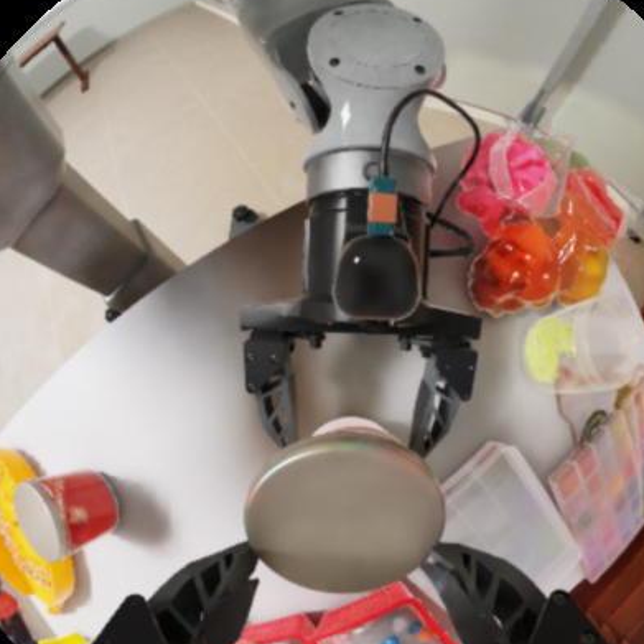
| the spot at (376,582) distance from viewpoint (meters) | 0.097 |
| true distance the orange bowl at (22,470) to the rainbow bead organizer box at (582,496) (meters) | 0.692 |
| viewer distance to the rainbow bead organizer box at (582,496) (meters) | 0.201 |
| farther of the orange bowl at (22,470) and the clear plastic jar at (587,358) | orange bowl |
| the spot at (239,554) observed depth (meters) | 0.093 |
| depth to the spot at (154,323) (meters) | 0.291 |
